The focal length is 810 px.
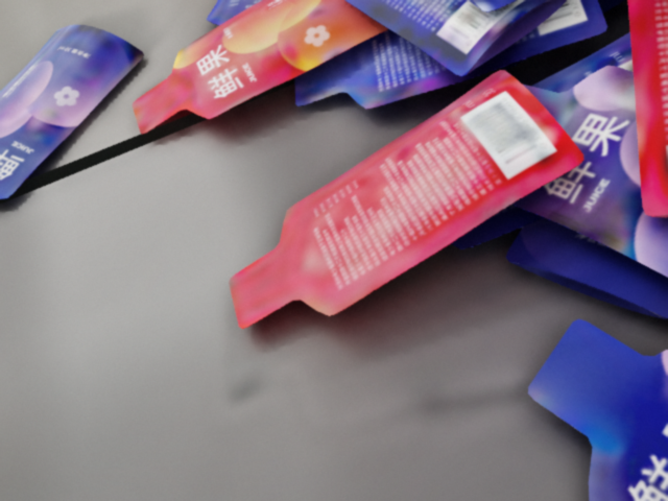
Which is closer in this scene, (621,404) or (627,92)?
(621,404)

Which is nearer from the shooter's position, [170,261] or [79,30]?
[170,261]

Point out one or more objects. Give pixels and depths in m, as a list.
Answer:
- blue sachet (51, 77): 0.419 m
- red sachet (283, 42): 0.379 m

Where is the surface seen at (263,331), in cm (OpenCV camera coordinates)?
(-2.7, 3.1, 30.8)

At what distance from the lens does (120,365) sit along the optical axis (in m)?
0.316

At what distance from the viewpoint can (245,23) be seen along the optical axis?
399 mm

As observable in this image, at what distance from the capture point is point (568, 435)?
0.841ft

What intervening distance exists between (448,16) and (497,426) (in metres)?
0.176

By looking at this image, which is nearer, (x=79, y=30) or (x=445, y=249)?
(x=445, y=249)

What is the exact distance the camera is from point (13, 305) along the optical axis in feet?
1.143

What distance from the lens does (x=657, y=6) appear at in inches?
11.61

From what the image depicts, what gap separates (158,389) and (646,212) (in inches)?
7.24

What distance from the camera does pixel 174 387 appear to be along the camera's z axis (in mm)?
303

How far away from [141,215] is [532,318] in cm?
17.8

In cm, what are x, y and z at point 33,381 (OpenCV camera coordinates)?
(-11.9, 5.2, 32.2)

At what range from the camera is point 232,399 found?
29.4 cm

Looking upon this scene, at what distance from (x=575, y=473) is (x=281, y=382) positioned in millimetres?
105

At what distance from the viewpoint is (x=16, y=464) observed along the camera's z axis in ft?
0.987
